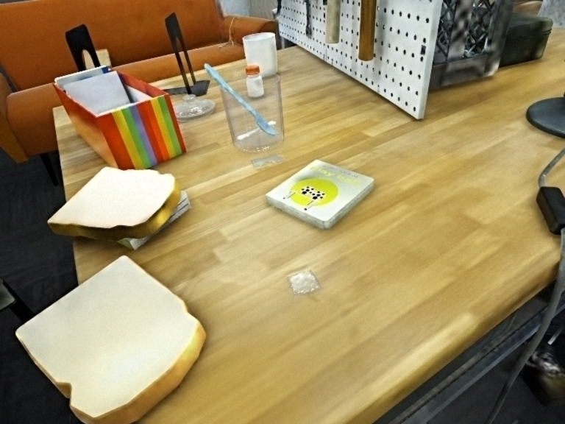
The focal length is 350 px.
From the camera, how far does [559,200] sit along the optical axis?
0.341 metres

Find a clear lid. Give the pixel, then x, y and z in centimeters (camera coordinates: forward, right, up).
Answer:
(190, 107), at (66.9, -17.7, 20.2)

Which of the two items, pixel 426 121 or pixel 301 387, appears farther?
pixel 426 121

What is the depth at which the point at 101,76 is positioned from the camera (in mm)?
602

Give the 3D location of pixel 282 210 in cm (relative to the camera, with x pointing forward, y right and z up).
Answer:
(40.9, 0.0, 0.1)

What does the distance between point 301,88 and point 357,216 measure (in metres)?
0.450

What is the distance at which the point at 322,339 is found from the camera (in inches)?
10.69

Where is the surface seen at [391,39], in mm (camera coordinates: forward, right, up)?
(582, 183, 289)

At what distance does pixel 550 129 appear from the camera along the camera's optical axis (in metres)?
0.480

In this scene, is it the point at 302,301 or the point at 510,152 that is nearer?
the point at 302,301

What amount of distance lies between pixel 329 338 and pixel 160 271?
18.2 centimetres

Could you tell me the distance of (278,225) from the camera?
15.28 inches

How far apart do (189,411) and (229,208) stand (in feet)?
0.763

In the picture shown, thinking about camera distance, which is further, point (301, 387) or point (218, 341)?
point (218, 341)

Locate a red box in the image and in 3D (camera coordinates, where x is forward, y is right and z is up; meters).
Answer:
(122, 143), at (0.487, -0.225, 0.097)

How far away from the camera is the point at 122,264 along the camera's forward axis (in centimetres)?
33.2

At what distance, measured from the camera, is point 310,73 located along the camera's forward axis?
0.821m

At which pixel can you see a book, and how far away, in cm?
(314,185), 42.2 cm

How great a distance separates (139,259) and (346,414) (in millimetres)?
253

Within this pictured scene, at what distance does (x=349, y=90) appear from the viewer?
70.3cm
